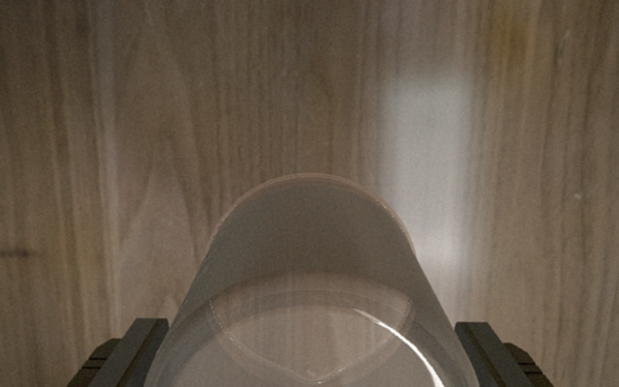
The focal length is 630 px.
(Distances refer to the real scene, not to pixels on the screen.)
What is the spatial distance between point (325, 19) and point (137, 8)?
3.00 inches

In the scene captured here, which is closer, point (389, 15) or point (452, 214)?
point (389, 15)

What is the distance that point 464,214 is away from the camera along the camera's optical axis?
0.280m

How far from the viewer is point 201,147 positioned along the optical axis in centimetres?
27.0

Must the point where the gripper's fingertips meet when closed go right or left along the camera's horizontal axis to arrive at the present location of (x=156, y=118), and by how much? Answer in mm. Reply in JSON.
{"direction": "left", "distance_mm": 65}

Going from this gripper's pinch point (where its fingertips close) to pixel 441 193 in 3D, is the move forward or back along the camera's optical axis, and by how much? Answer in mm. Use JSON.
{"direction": "forward", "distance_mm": 125}

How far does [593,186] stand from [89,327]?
234 millimetres

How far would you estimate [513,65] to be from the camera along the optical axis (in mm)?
264

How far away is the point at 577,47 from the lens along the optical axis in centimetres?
26.3

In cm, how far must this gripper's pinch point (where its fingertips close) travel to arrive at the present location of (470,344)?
3.8

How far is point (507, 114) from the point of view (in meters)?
0.269

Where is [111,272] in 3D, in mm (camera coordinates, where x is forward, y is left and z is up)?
(283, 88, -35)

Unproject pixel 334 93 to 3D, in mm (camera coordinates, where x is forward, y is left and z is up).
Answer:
(266, -10, 42)

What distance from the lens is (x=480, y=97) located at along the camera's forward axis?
267mm

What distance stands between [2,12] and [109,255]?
110 millimetres

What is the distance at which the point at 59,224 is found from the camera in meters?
0.277

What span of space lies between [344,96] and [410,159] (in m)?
0.039

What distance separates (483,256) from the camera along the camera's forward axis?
285 mm

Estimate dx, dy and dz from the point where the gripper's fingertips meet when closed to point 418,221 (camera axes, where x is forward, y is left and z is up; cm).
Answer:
(12.8, -4.8, 2.7)

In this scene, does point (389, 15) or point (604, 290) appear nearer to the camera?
point (389, 15)

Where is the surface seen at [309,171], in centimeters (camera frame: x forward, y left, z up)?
(27.4, 0.0, 0.9)

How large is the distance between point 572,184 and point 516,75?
0.055 meters

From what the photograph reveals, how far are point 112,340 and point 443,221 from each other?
0.173 m

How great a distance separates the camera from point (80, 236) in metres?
0.279

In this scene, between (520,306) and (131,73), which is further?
(520,306)
